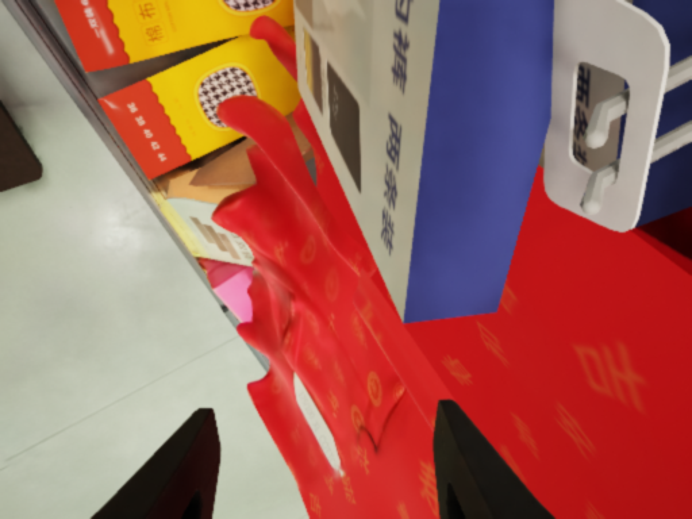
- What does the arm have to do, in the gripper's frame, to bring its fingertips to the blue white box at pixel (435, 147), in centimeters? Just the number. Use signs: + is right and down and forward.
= (2.4, -4.6, 3.8)
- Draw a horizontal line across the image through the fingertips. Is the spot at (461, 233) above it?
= yep
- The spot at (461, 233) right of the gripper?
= yep
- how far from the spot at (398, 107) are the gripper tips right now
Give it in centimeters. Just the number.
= 7.6
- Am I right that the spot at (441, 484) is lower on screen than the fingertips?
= yep
